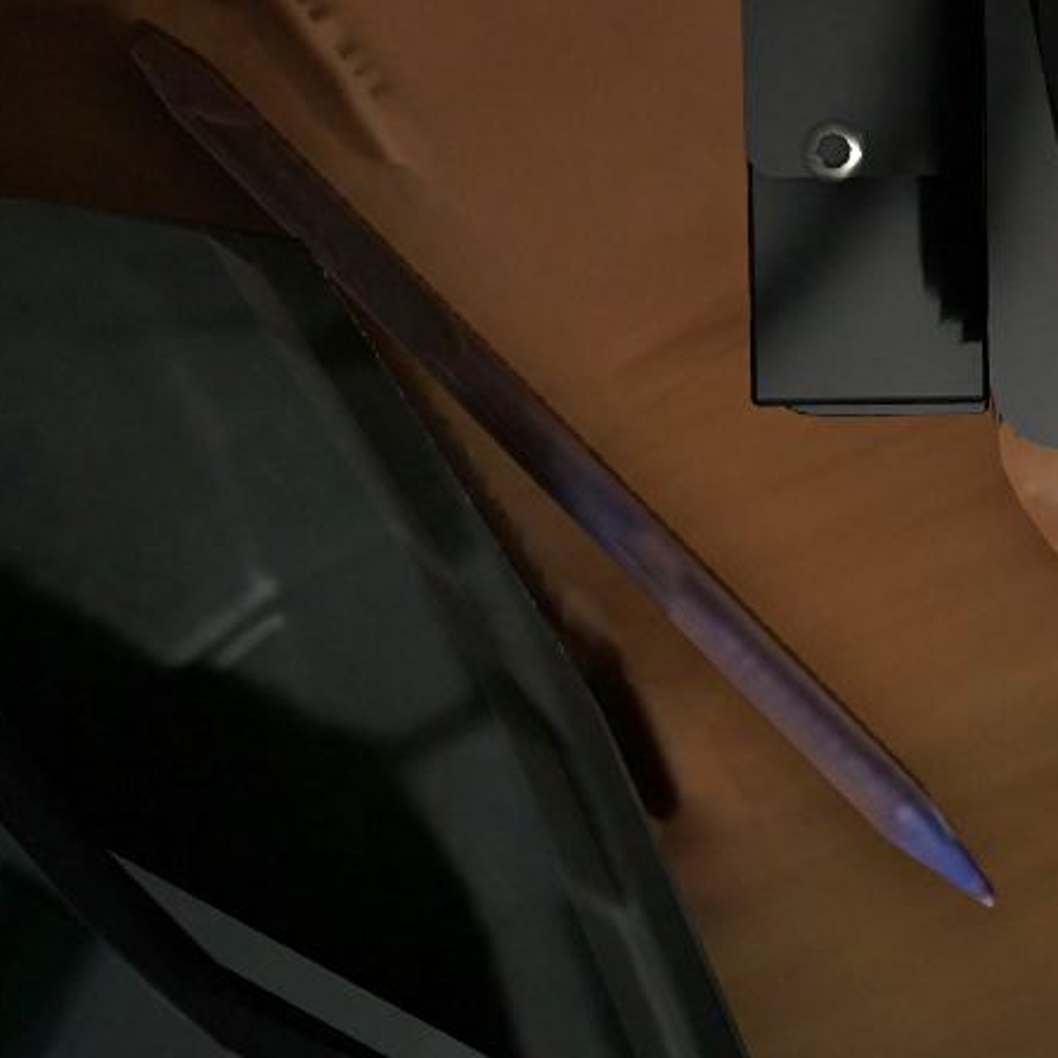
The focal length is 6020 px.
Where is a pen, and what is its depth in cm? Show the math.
Location: (259, 162)
Endpoints: (137, 39), (993, 905)
Size in the image = √((993 - 137)² + (905 - 39)²) = 1218 px
Physical size ≈ 15.2 cm
Distance from the camera = focal length · physical size / size in the image = 6020 · 15.2 / 1218 = 75.1 cm
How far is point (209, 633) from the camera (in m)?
0.64
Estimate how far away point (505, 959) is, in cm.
63.4
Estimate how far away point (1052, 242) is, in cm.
48.4
